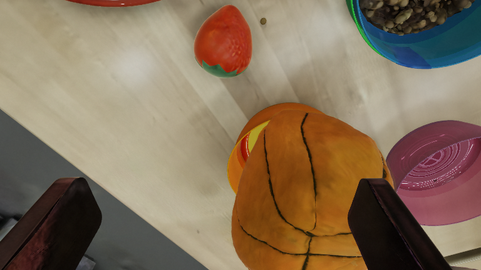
How wide should I open the fingers to get around the toy strawberry seen at (215,45)?
A) 2.4 centimetres
B) 4.4 centimetres
B
Need depth of the toy strawberry seen at (215,45) from the camera.
A) 28.3 centimetres
B) 16.3 centimetres
B
